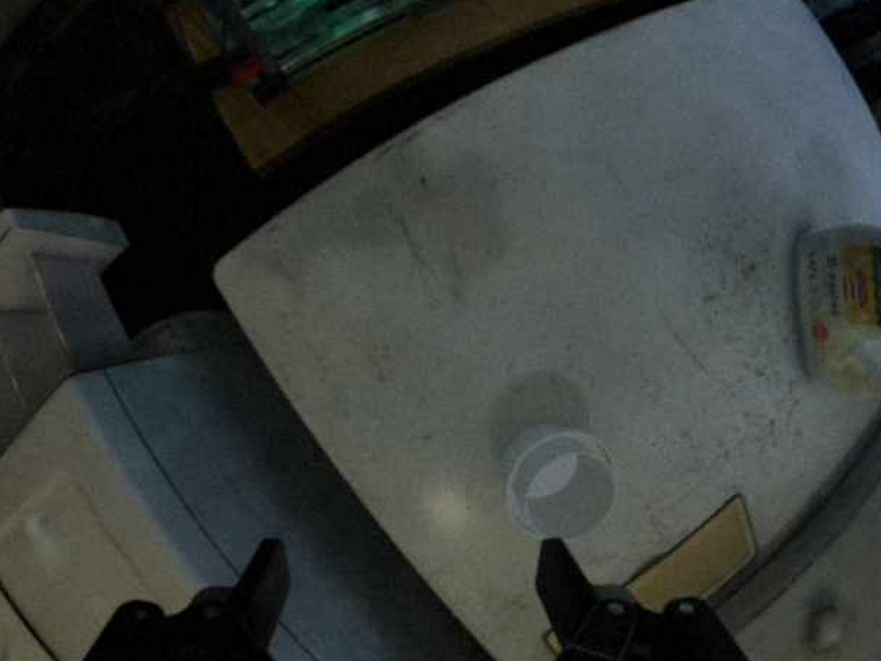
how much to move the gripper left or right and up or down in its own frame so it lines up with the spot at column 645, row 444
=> right: 181 mm, then down: 18 mm
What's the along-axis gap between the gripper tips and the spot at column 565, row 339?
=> 150 mm
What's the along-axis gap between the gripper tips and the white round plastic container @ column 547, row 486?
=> 143 mm
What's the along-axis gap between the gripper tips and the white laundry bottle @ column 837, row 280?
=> 91 mm
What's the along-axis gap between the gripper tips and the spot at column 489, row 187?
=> 152 mm
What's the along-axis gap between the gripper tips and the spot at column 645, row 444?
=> 147 mm
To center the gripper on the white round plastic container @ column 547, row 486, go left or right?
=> right
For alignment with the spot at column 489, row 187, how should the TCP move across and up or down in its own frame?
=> right: 54 mm, then up: 166 mm
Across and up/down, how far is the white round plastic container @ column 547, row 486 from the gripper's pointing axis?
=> right: 100 mm, then down: 44 mm
